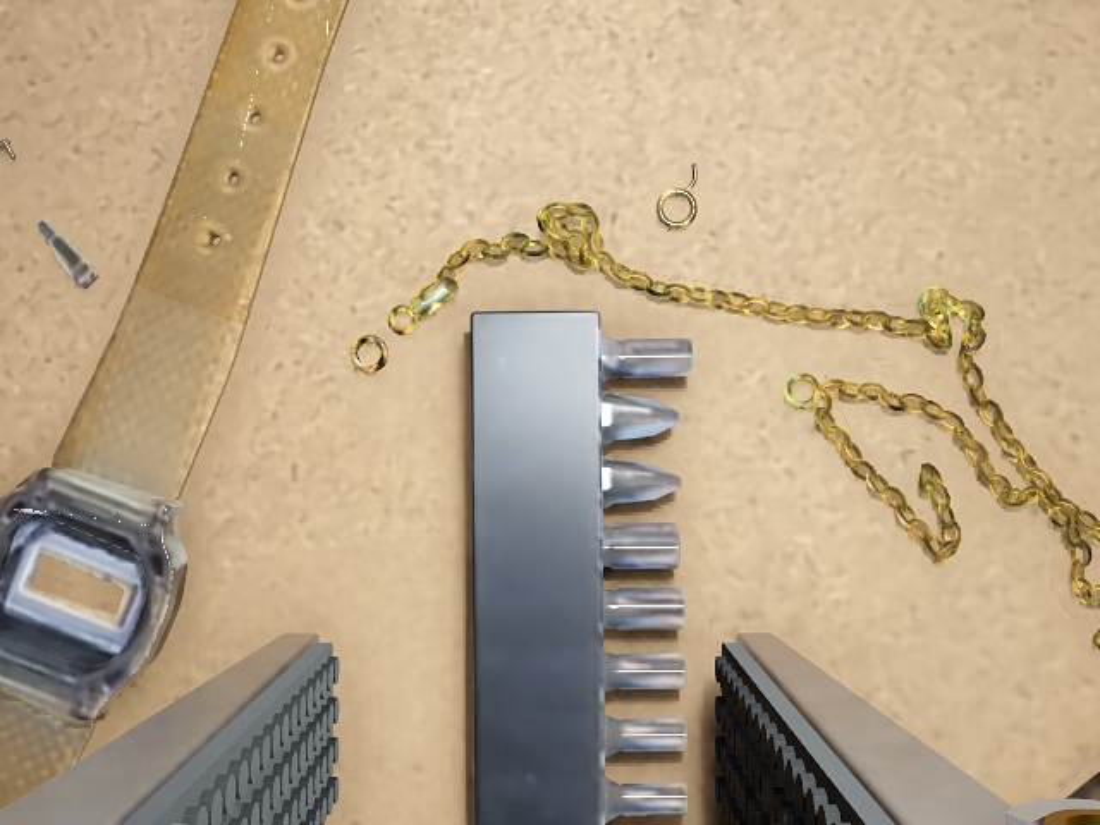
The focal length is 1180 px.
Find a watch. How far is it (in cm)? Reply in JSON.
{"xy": [174, 337], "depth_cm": 16.0}
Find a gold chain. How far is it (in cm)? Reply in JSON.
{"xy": [425, 299], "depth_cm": 15.9}
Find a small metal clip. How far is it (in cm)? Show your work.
Location: (86, 274)
Opposite edges: (41, 220), (91, 283)
Size in the image = sqrt((91 - 41)**2 + (283 - 220)**2) = 80 px
Actual size ~ 1.1 cm
Depth = focal length * actual size / size in the image = 1180 * 1.1 / 80 = 16.2 cm
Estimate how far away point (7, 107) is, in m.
0.16
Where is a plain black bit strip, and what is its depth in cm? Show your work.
Location: (516, 708)
Opposite edges: (473, 567), (676, 567)
Size in the image = 676 - 473 = 203 px
Actual size ~ 2.7 cm
Depth = focal length * actual size / size in the image = 1180 * 2.7 / 203 = 15.7 cm
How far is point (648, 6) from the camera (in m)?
0.16
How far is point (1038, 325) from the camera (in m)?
0.16
